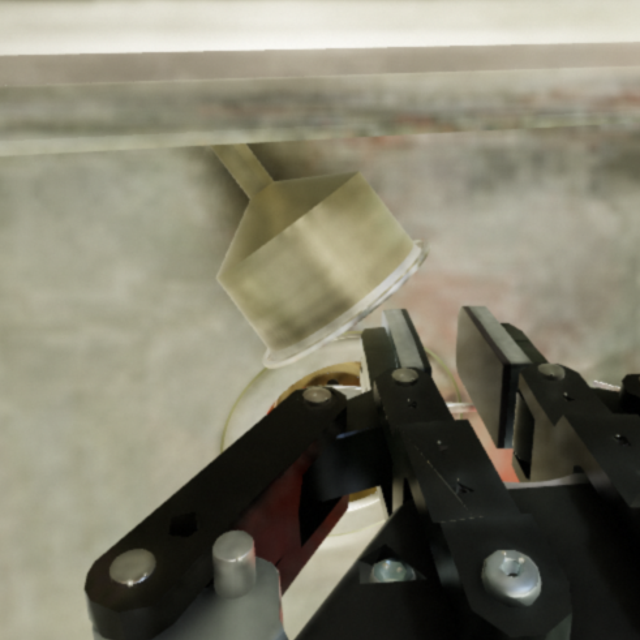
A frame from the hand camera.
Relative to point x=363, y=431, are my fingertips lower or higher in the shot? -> Higher.
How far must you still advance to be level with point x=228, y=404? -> 0.08 meters.
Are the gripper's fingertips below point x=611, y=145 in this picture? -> Yes.
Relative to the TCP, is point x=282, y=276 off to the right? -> No.
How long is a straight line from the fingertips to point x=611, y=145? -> 0.14 meters.
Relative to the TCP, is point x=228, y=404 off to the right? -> No.
